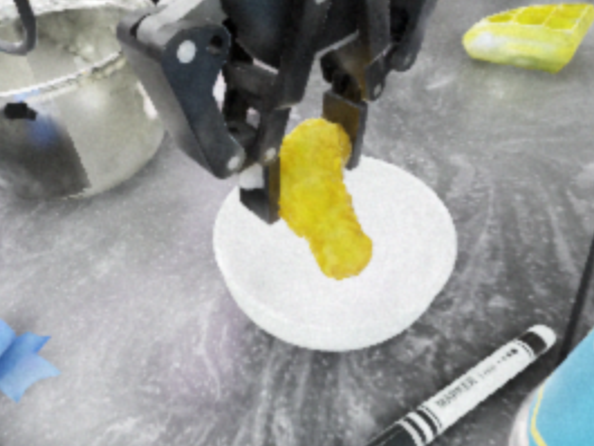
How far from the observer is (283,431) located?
207mm

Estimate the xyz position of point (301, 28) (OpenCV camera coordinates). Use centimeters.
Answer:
(-0.3, -6.2, 14.1)

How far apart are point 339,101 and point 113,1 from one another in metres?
0.247

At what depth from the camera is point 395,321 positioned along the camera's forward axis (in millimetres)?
195

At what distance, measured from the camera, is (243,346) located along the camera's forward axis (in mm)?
235

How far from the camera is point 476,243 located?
291 mm

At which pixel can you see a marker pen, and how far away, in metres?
(433, 415), 0.206 metres

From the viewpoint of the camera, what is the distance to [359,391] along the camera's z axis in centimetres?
22.3

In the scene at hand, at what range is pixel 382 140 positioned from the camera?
1.181ft

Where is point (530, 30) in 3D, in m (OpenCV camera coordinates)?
(0.174, -0.159, 0.408)

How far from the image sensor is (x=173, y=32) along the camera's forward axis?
0.113 meters

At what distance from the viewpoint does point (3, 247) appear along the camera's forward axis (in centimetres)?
27.2

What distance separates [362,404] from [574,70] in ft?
1.162
